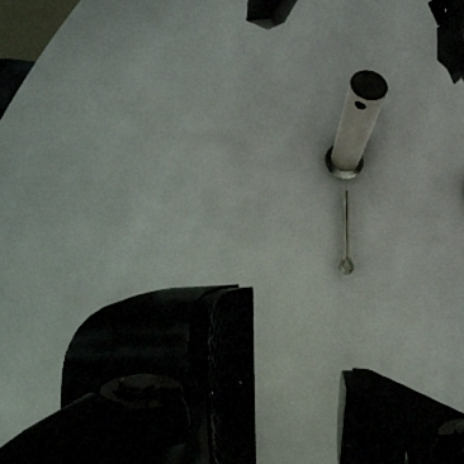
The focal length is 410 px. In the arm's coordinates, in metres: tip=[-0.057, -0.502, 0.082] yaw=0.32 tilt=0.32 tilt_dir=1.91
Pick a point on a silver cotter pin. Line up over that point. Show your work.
Silver cotter pin: at (348, 250)
Where the gripper would land: (287, 374)
Offset right in the image ≈ 0.027 m
Offset up in the image ≈ 0.054 m
Image right, in the arm's axes = (cos(yaw), sin(yaw)) = (cos(0.32), sin(0.32)) = (0.949, 0.315)
Image up, in the arm's axes = (-sin(yaw), cos(yaw)) = (-0.315, 0.949)
Move = offset right × image right + offset up × image up = 0.027 × (0.949, 0.315) + 0.054 × (-0.315, 0.949) = (0.009, 0.060) m
New position = tip + move = (-0.057, -0.502) + (0.009, 0.060) = (-0.048, -0.442) m
Length of the move = √(0.009² + 0.060²) = 0.061 m
Already lined up (within 0.02 m)? 0.061 ≥ 0.02, so no
